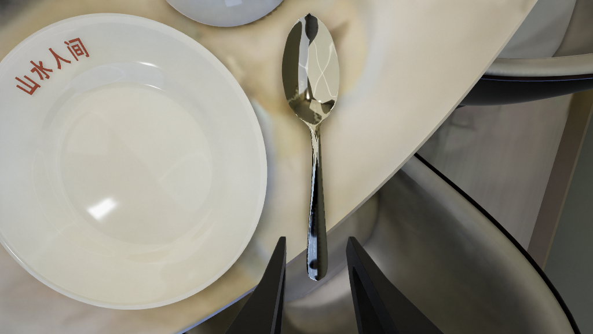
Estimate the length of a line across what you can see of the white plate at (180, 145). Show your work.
Real size ≈ 20.3 cm
Edge pixels: (133, 15), (133, 309)
Apparent size = 309 - 15 = 294 px
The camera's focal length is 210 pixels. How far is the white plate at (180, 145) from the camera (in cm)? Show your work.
Depth = focal length · real size / apparent size = 210 · 20.3 / 294 = 14.5 cm
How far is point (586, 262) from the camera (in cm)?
78.2
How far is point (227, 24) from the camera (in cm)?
15.2
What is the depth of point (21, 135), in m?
0.149
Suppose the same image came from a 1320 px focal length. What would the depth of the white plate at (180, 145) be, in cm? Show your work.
Depth = focal length · real size / apparent size = 1320 · 20.3 / 294 = 91.1 cm
